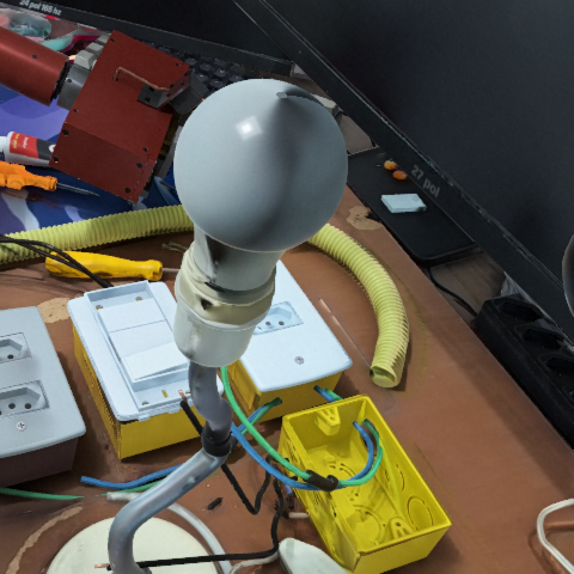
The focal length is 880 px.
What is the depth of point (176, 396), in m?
0.587
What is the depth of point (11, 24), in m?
1.029
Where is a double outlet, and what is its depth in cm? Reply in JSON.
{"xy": [40, 432], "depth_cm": 55.3}
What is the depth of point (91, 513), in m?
0.575
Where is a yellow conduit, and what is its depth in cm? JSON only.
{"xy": [382, 285], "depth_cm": 73.3}
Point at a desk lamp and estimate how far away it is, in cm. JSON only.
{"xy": [249, 178], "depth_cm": 28.5}
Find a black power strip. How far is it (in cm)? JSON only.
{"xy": [537, 362], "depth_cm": 69.8}
